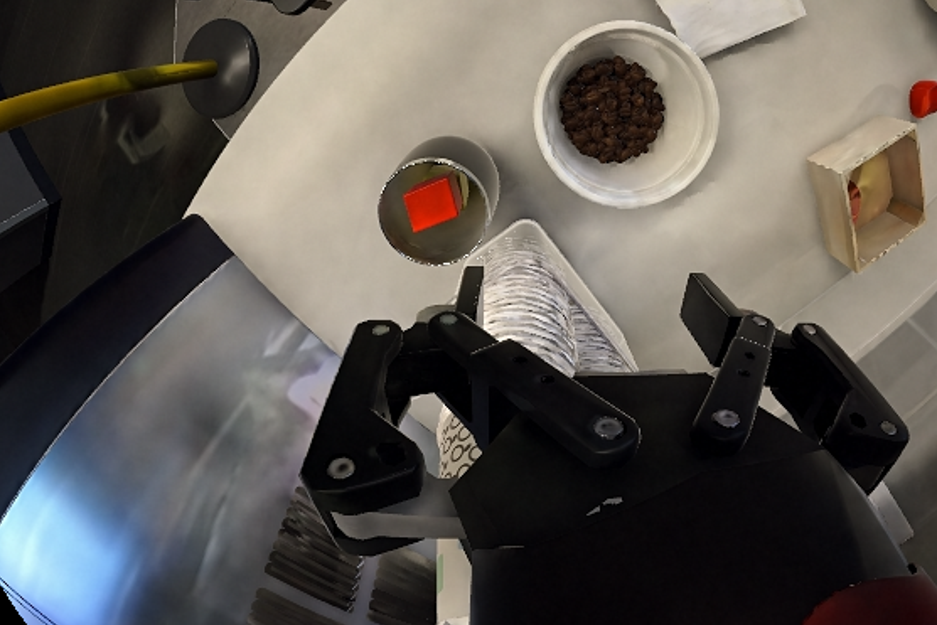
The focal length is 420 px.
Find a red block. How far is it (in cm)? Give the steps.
Position in the image: (432, 194)
Edges: (426, 180), (441, 222)
Apparent span = √((441 - 426)² + (222 - 180)²) = 45 px
Physical span ≈ 3.2 cm
Depth = focal length · physical span / apparent span = 420 · 3.2 / 45 = 29.9 cm
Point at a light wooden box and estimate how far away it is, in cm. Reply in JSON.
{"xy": [900, 204], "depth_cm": 36.3}
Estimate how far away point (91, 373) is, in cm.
20.5
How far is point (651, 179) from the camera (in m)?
0.346
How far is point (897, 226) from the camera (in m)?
0.359
